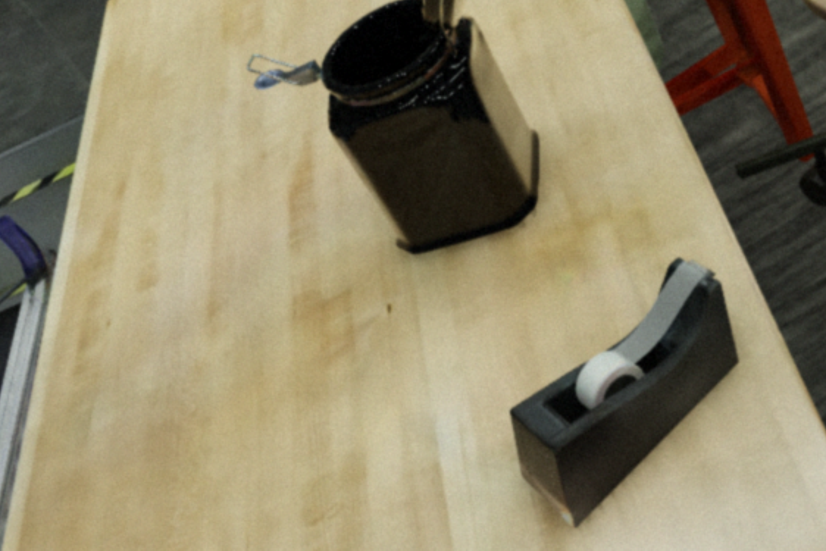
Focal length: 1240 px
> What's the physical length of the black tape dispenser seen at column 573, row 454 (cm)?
16 cm.
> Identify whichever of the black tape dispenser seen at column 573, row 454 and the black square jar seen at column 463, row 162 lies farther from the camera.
The more distant is the black square jar.
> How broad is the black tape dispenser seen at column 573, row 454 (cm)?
It's about 7 cm across.
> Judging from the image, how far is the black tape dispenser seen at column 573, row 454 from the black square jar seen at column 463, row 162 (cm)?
27 cm
